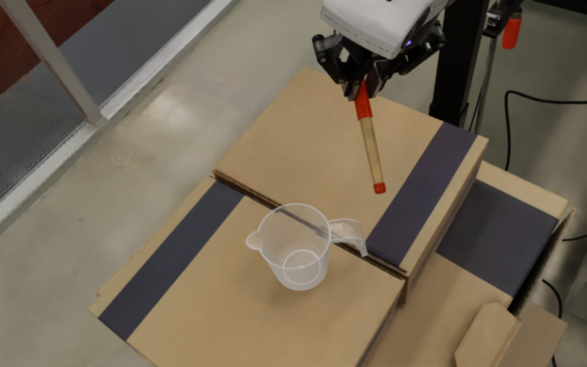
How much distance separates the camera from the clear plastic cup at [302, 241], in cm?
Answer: 63.5
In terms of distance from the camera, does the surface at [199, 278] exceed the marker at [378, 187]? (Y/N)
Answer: Y
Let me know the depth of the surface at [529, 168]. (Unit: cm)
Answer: 146.9
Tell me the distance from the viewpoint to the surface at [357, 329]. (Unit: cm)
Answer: 57.0
